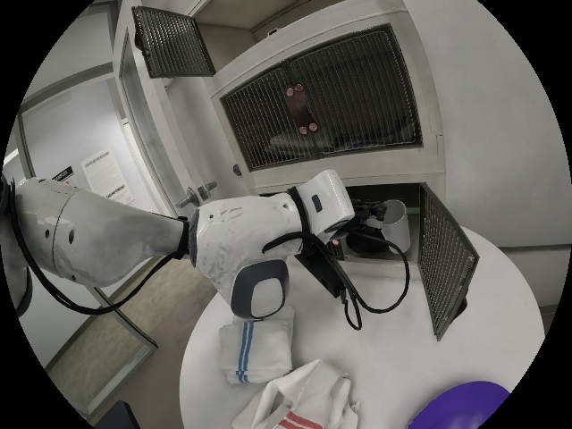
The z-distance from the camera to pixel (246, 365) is 0.302 m.
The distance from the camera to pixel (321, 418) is 0.166 m.
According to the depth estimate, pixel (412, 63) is 0.184 m from the camera.
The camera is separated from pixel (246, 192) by 1.036 m.
